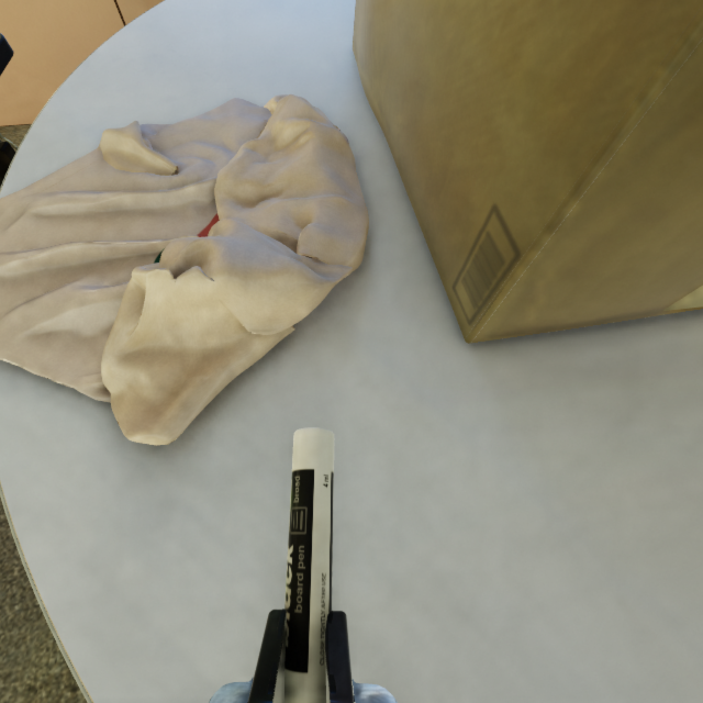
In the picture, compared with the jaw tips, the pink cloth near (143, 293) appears higher.
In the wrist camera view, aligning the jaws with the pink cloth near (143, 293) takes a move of 11.7cm to the left and 14.5cm up.
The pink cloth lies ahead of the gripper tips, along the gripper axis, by 10.5cm.
